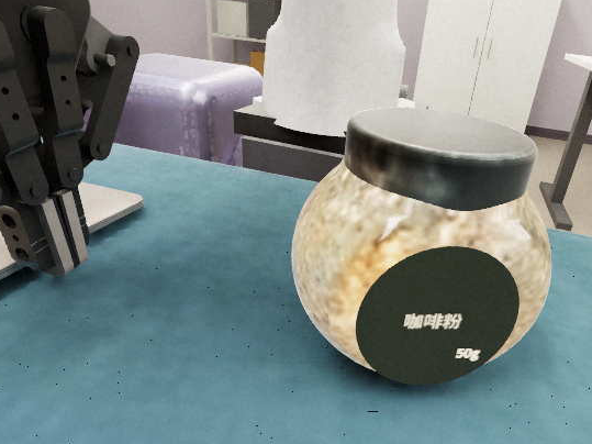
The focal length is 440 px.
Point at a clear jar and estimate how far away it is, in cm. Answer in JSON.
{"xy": [433, 303], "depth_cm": 14.4}
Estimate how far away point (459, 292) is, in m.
0.143
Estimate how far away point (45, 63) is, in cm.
15.8
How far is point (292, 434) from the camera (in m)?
0.147
